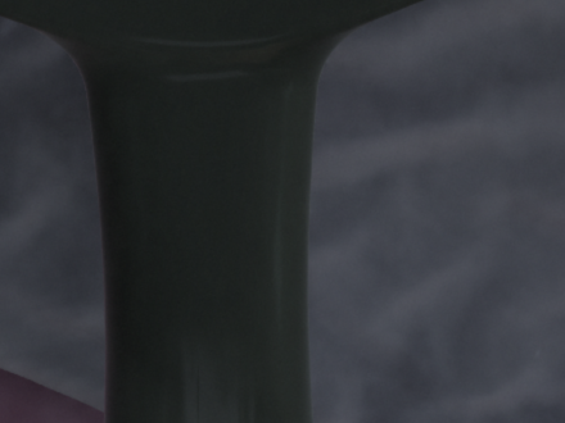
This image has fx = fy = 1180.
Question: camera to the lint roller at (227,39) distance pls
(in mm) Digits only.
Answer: 114

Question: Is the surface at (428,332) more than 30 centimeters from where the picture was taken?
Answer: No

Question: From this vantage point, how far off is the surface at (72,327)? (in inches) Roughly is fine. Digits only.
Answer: 8

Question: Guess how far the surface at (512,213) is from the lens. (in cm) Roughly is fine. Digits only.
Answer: 22

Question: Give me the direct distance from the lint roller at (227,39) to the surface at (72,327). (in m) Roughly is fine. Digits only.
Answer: 0.11

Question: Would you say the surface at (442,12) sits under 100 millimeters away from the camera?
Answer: No

